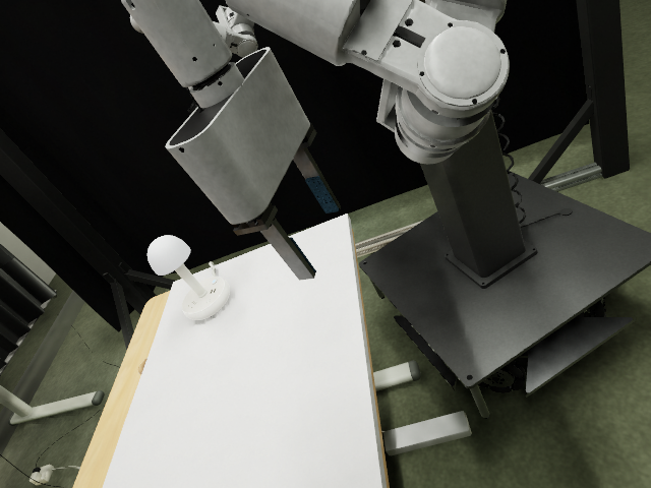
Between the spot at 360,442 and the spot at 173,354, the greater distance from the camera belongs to the spot at 173,354.
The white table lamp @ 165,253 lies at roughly 95.2 cm from the camera.
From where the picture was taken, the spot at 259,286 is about 104.6 cm away.
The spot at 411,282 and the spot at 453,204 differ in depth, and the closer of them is the spot at 453,204.
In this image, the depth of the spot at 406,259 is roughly 137.6 cm.
